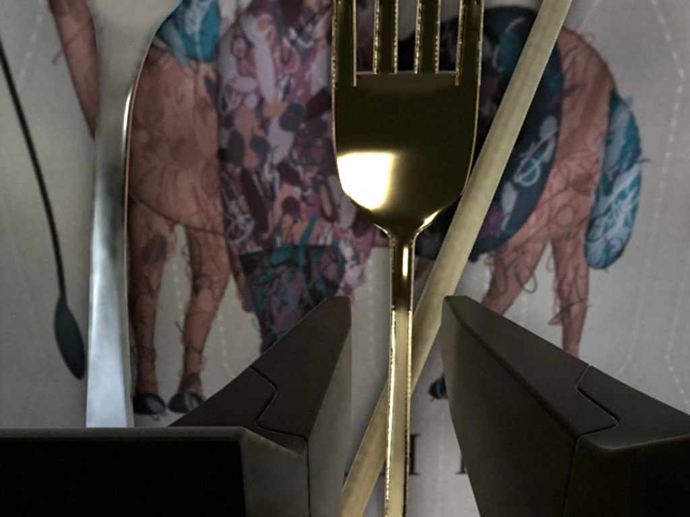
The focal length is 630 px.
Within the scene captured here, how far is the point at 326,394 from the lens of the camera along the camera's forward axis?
71mm

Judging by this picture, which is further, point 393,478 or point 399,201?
point 393,478

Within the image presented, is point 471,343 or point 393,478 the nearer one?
point 471,343

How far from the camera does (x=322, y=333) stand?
0.09 metres

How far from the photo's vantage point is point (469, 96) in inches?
4.29

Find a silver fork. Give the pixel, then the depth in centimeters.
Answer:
(123, 61), 10.3 centimeters

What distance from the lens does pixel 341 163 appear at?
114mm

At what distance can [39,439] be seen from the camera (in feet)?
0.12

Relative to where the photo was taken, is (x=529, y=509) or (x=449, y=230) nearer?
(x=529, y=509)

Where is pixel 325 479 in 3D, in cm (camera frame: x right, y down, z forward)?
(-0.2, 2.6, 7.4)

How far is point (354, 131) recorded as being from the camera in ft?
0.37

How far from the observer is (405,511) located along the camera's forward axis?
142mm

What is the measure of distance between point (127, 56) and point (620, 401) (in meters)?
0.09

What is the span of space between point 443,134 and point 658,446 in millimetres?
75

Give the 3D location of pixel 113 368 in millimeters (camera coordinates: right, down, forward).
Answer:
(-46, 22, 125)

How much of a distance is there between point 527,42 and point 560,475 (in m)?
0.07

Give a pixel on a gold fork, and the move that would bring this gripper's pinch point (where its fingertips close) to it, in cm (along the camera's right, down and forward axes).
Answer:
(396, 141), offset (0.0, -3.3, 0.2)

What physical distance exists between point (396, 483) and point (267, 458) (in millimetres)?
102

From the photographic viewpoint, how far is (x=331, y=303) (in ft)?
0.34
